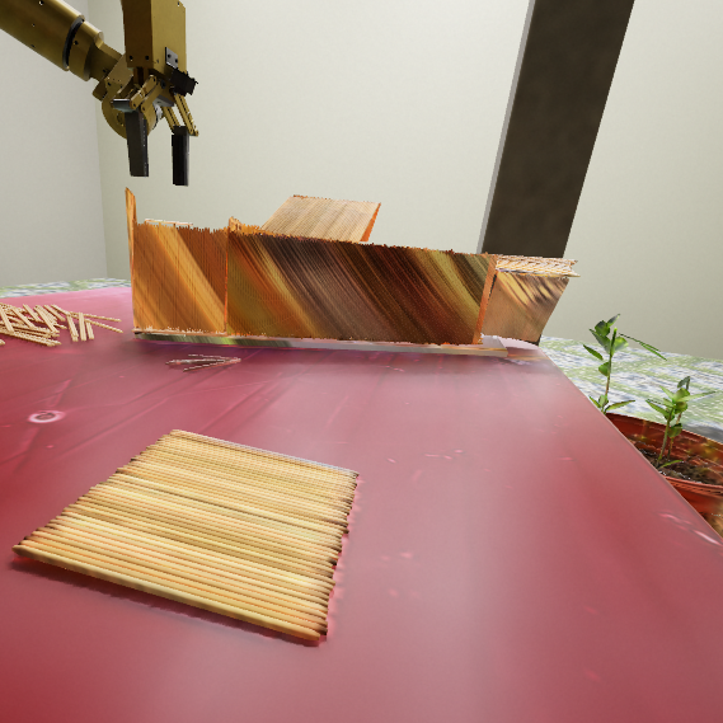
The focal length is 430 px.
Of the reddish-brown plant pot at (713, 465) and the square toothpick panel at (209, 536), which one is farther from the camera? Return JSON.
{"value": "reddish-brown plant pot"}

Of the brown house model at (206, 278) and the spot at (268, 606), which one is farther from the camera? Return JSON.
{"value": "brown house model at (206, 278)"}

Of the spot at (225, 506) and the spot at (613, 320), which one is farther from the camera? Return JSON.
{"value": "spot at (613, 320)"}

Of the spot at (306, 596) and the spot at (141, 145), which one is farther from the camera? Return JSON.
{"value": "spot at (141, 145)"}

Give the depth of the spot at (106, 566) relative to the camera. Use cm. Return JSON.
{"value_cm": 8}

